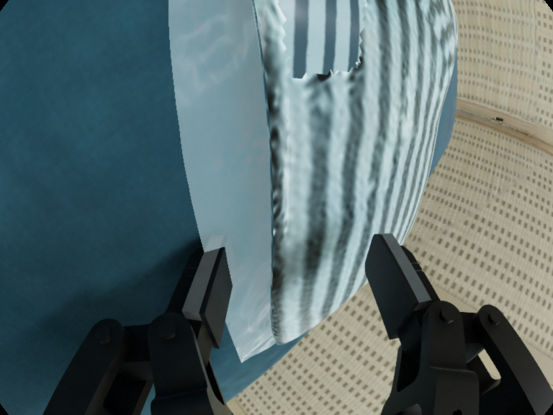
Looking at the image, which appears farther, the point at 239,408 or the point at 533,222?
the point at 239,408

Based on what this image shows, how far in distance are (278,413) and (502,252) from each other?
562 millimetres

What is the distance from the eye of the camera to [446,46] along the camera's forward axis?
96mm

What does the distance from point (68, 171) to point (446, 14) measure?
0.702 ft

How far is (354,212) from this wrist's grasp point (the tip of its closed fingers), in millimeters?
36

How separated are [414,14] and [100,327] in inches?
6.94

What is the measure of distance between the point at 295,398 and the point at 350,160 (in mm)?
505

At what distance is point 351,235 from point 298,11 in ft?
0.330

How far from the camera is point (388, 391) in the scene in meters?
0.287

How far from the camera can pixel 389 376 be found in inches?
11.81

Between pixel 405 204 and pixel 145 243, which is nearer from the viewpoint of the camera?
pixel 145 243

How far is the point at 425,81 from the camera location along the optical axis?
98 mm

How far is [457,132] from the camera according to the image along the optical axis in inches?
17.31

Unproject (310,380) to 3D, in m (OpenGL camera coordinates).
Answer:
(0.069, -0.347, -0.377)

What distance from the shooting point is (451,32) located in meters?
0.096

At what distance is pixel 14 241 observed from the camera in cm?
3.9

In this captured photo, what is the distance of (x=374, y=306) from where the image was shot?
0.370 m

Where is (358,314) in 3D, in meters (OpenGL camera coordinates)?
(0.152, -0.197, -0.382)

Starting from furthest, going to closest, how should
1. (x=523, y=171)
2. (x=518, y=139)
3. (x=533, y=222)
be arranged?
(x=518, y=139), (x=523, y=171), (x=533, y=222)

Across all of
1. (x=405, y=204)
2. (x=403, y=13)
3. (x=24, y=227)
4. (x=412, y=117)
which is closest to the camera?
(x=24, y=227)

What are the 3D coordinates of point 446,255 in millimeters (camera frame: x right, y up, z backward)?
(306, -87, -339)

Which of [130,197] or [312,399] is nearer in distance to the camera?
[130,197]

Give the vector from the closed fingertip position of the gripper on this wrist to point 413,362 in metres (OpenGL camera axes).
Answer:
(0.033, -0.030, 0.036)

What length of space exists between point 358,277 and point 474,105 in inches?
24.56

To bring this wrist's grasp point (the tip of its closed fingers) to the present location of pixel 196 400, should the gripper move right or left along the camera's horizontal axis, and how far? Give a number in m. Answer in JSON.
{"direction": "left", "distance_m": 0.025}

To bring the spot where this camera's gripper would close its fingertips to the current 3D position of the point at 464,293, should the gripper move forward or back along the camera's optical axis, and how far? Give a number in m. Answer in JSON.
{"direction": "forward", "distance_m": 0.198}

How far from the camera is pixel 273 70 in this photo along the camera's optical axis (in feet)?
0.183
